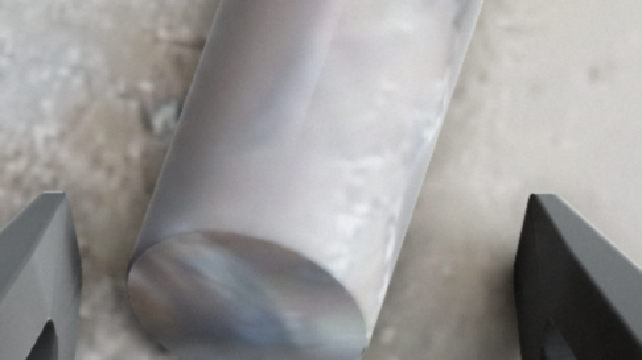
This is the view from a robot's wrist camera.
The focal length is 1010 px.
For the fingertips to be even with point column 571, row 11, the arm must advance 2.2 cm.
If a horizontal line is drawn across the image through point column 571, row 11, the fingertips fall below it.
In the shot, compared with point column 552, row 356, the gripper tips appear higher.
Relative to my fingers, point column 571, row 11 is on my right.
